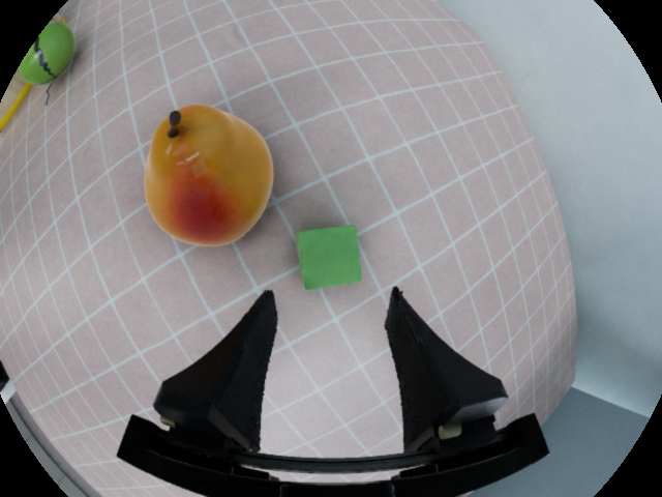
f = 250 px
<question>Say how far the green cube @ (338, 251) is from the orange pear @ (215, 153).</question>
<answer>0.084 m</answer>
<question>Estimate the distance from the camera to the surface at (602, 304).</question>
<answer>0.216 m</answer>
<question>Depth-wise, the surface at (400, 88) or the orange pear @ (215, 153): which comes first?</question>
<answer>the orange pear @ (215, 153)</answer>
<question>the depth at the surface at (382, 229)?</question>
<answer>0.183 m</answer>
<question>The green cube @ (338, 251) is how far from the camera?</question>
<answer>0.142 m</answer>
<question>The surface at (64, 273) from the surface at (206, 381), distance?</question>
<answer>0.207 m</answer>
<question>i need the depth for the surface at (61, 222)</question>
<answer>0.125 m</answer>
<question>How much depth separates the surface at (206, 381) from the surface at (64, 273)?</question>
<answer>0.066 m</answer>
